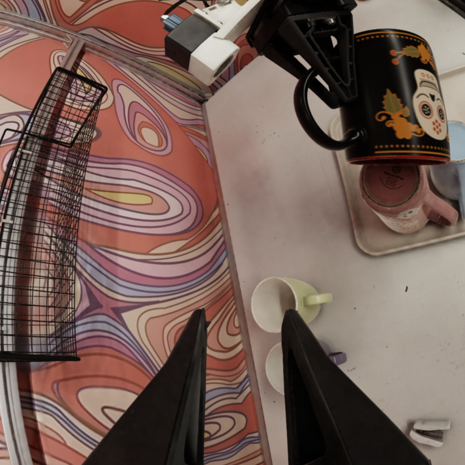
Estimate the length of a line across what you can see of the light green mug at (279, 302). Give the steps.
Physical span: about 10.9 cm
Endpoints: (251, 312), (316, 291)
Apparent span = sqrt((316 - 251)^2 + (312 - 291)^2) = 68 px
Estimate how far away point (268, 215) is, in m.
0.542
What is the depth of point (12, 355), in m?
0.147
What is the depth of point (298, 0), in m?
0.143
